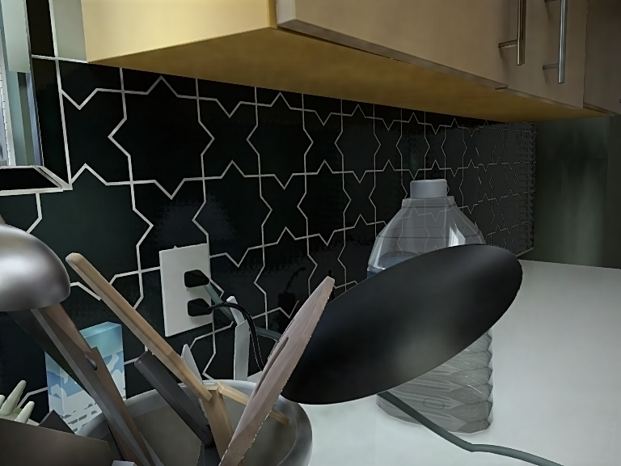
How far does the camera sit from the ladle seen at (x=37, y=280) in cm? 23.7 centimeters
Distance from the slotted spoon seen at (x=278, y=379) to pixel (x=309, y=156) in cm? 67.4 centimeters
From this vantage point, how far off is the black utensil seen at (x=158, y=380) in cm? 29.5 centimeters
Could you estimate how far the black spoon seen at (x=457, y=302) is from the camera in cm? 24.3 centimeters
